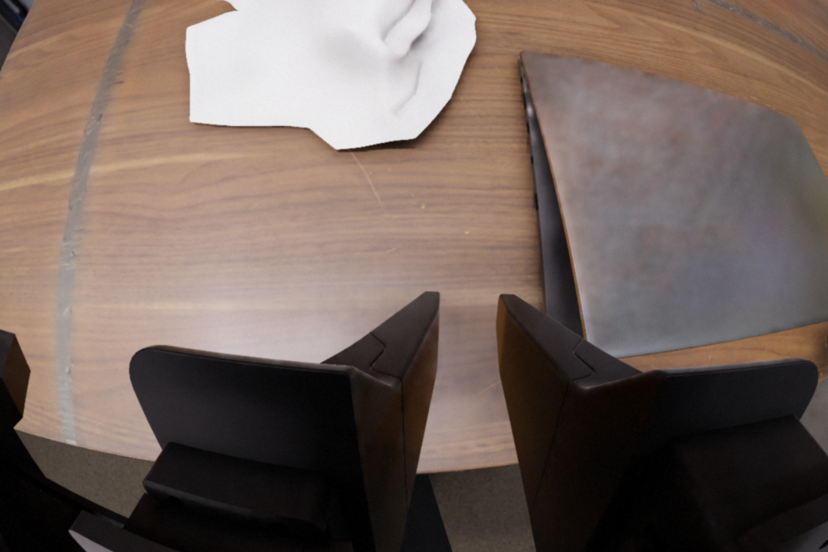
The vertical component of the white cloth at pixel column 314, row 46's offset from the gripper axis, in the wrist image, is 10.0 centimetres up.
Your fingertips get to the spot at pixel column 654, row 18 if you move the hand 21.0 centimetres to the right, 16.8 centimetres up and 31.4 centimetres forward.
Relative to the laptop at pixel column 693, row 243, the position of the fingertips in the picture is lower.
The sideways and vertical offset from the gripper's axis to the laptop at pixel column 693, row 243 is 15.3 centimetres to the right and 2.0 centimetres down.
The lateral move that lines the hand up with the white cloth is 9.6 centimetres to the left.
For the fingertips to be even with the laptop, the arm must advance 12.4 centimetres.
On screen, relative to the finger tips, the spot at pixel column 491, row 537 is lower.
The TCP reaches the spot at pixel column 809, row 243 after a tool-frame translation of 31.0 centimetres to the right, 2.4 centimetres down and 15.0 centimetres forward.
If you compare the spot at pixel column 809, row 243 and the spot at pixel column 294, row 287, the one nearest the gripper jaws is the spot at pixel column 294, row 287.
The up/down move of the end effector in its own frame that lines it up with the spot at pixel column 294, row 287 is 5.3 centimetres down.
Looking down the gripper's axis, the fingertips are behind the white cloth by 17.7 centimetres.
